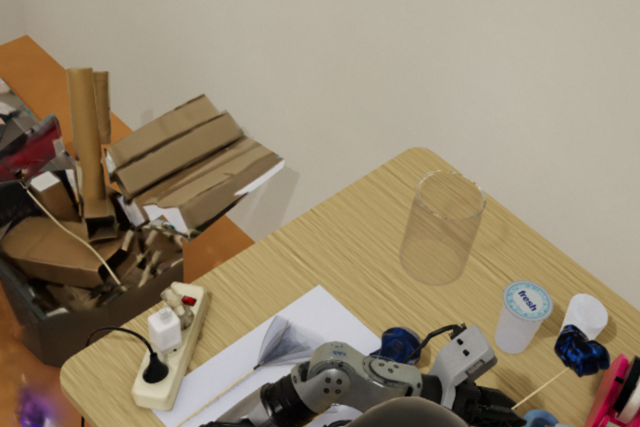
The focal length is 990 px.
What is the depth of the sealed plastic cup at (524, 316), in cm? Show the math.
True size ≈ 10.9 cm
Edge pixels: (517, 353), (531, 281)
Apparent size = √((531 − 517)² + (353 − 281)²) = 73 px
Depth = focal length × true size / apparent size = 990 × 10.9 / 73 = 147.8 cm
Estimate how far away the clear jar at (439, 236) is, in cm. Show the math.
True size ≈ 17.1 cm
Edge pixels: (427, 285), (455, 173)
Apparent size = √((455 − 427)² + (285 − 173)²) = 115 px
Depth = focal length × true size / apparent size = 990 × 17.1 / 115 = 147.2 cm
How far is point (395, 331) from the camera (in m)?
1.33
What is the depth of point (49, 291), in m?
1.95
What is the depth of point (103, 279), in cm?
194.9
